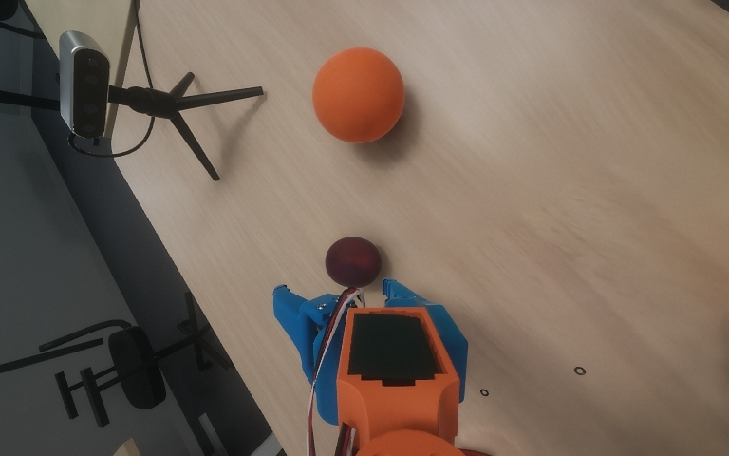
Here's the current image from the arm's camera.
Question: Along the viewing direction, how far away is the dark purple plum at pixel x=355, y=267?
Answer: It's roughly 232mm from the lens.

Question: Along the viewing direction, how far away is pixel x=512, y=380?
Answer: It's roughly 227mm from the lens.

Question: Along the viewing direction, how far away is the orange fruit at pixel x=349, y=76?
Answer: It's roughly 181mm from the lens.

Question: Along the viewing direction, how far away is pixel x=415, y=316?
Answer: It's roughly 96mm from the lens.

Question: Along the viewing direction, how far away is pixel x=484, y=438?
Answer: It's roughly 248mm from the lens.

